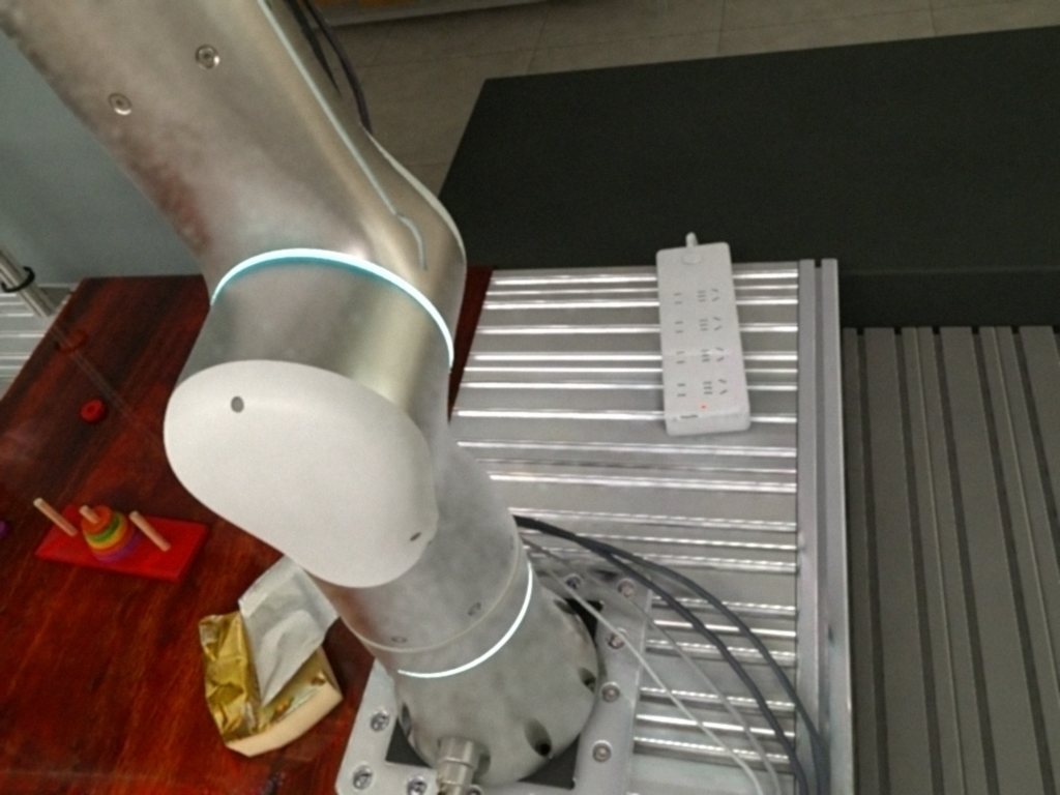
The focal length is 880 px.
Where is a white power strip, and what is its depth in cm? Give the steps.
Position in the image: (687, 304)
Endpoints: (661, 342), (739, 336)
Size in pixels = sqrt((739 - 661)**2 + (342 - 336)**2) = 78 px
Actual size ~ 7.7 cm
Distance = focal length * actual size / size in pixels = 880 * 7.7 / 78 = 86.9 cm
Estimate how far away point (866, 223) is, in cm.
106.2
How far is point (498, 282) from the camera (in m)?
1.060
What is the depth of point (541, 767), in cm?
65.0
